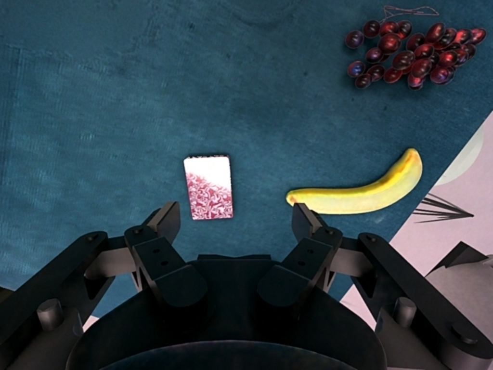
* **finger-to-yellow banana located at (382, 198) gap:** 22.9 centimetres
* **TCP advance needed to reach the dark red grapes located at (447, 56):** 11.1 centimetres
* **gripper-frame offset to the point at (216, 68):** left: 2.5 centimetres; up: 12.4 centimetres; forward: 14.8 centimetres
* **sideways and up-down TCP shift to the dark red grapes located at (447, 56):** right: 22.8 centimetres; up: 12.9 centimetres
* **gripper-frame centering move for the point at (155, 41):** left: 9.6 centimetres; up: 15.2 centimetres
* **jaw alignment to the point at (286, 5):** right: 5.7 centimetres; up: 18.8 centimetres
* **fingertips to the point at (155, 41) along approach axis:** 14.8 centimetres
